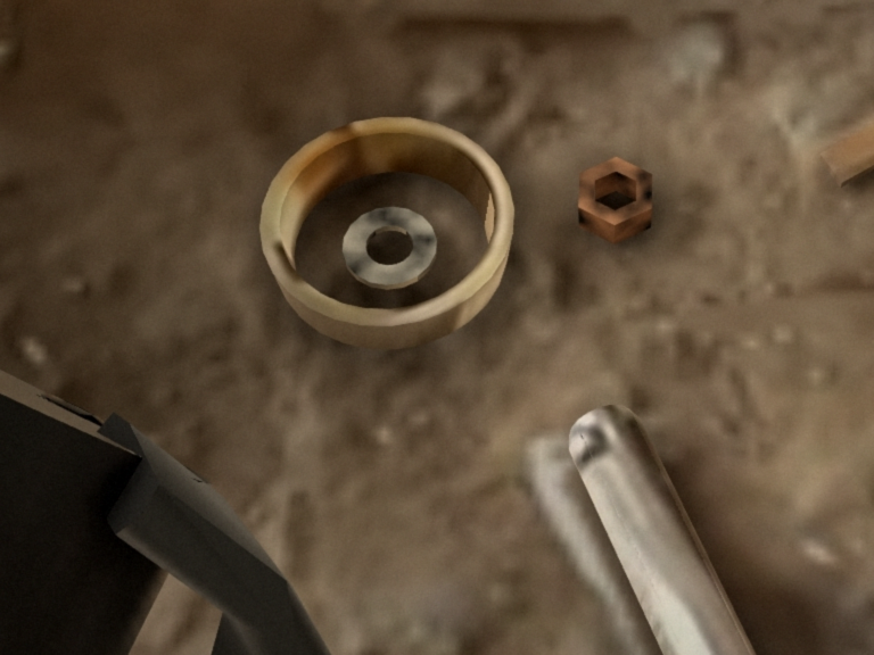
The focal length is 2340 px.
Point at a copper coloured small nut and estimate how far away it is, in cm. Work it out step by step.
Location: (619, 229)
Edges: (615, 156), (615, 244)
Apparent size = 244 - 156 = 88 px
Physical size ~ 1.6 cm
Distance = focal length * physical size / apparent size = 2340 * 1.6 / 88 = 42.5 cm
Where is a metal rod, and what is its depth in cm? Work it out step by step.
Location: (681, 593)
Edges: (619, 558), (691, 523)
Apparent size = sqrt((691 - 619)**2 + (558 - 523)**2) = 80 px
Physical size ~ 1.3 cm
Distance = focal length * physical size / apparent size = 2340 * 1.3 / 80 = 38.0 cm
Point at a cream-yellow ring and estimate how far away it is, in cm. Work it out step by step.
Location: (297, 197)
Edges: (260, 233), (513, 233)
Apparent size = 513 - 260 = 253 px
Physical size ~ 4.4 cm
Distance = focal length * physical size / apparent size = 2340 * 4.4 / 253 = 40.7 cm
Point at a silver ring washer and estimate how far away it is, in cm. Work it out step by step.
Location: (426, 243)
Edges: (342, 248), (436, 248)
Apparent size = 436 - 342 = 94 px
Physical size ~ 1.7 cm
Distance = focal length * physical size / apparent size = 2340 * 1.7 / 94 = 42.3 cm
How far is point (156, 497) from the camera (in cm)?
14.3
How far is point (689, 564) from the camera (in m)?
0.37
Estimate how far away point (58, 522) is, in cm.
14.1
